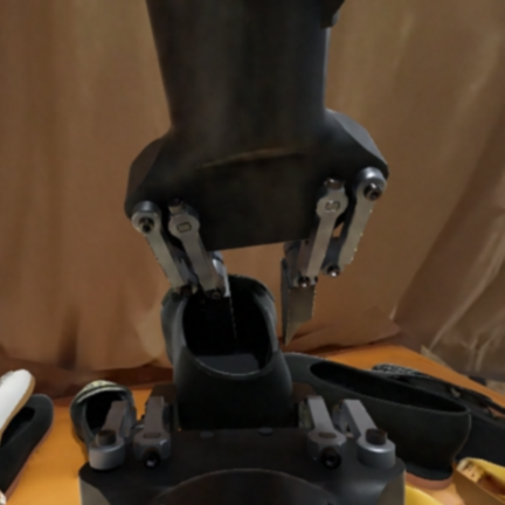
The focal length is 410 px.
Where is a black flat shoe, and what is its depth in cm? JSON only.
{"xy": [430, 479], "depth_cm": 42.0}
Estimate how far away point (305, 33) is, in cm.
9.8
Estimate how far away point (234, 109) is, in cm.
10.7
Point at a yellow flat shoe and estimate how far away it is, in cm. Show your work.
Position in the image: (489, 476)
Endpoints: (479, 486), (494, 464)
Size in the image = √((494 - 479)² + (486 - 464)²) = 27 px
Real size ≈ 2.6 cm
Distance = focal length · real size / size in the image = 410 · 2.6 / 27 = 39.5 cm
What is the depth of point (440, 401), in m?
0.455
